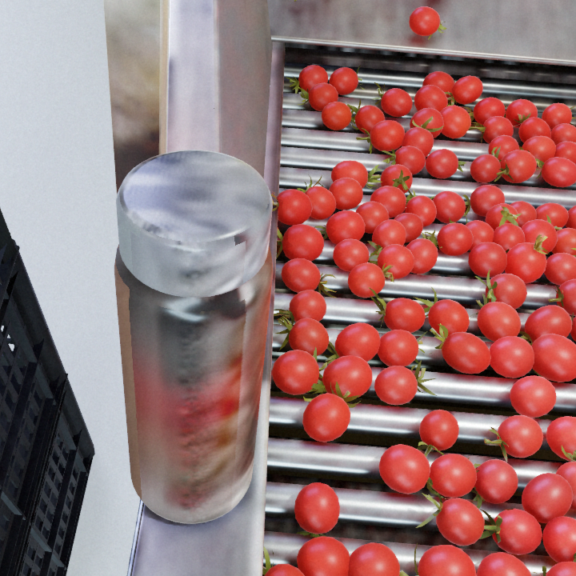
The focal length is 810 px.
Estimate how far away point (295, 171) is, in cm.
70.2
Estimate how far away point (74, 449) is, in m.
1.124
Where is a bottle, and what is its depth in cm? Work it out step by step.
Position in the image: (199, 464)
Endpoints: (123, 383), (261, 385)
Size in pixels = √((261 − 123)² + (385 − 383)²) = 138 px
Physical size ≈ 6.2 cm
Depth = focal length × physical size ÷ size in pixels = 810 × 6.2 ÷ 138 = 36.4 cm
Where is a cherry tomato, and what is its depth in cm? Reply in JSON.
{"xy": [491, 123], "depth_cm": 74.5}
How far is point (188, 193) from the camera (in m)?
0.308
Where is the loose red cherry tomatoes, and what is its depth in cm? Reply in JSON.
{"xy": [522, 227], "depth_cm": 63.3}
